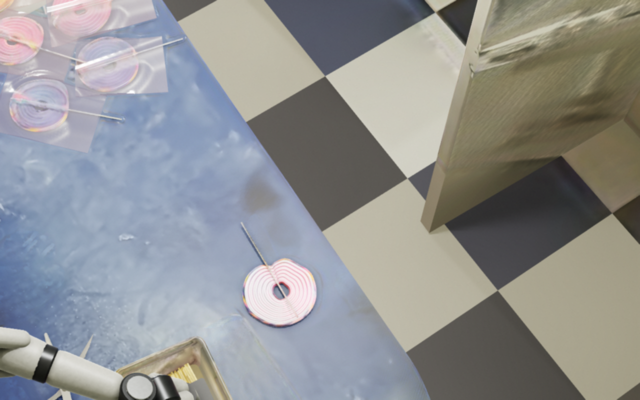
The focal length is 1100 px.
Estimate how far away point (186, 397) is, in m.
1.95
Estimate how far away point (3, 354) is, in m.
1.81
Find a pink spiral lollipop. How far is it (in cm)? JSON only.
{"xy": [301, 302], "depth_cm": 223.8}
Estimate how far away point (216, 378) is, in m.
2.08
